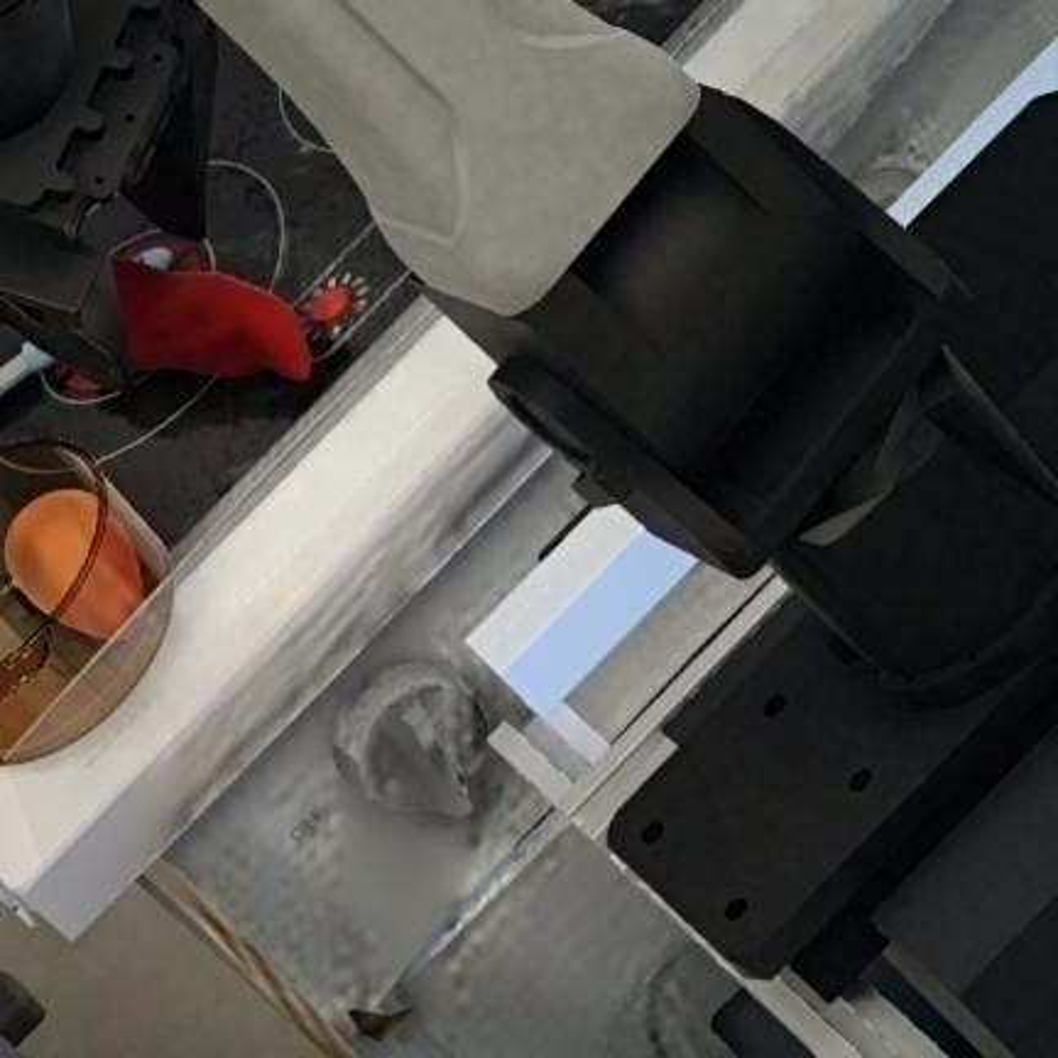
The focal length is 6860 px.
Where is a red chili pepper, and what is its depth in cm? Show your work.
Location: (216, 322)
Endpoints: (207, 374), (213, 272)
Apparent size = sqrt((213 - 207)**2 + (374 - 272)**2) = 102 px
Actual size ~ 2.8 cm
Distance = focal length * actual size / apparent size = 6860 * 2.8 / 102 = 188.3 cm
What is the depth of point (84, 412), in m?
1.90
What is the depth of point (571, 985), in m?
1.89
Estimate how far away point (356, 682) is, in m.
1.82
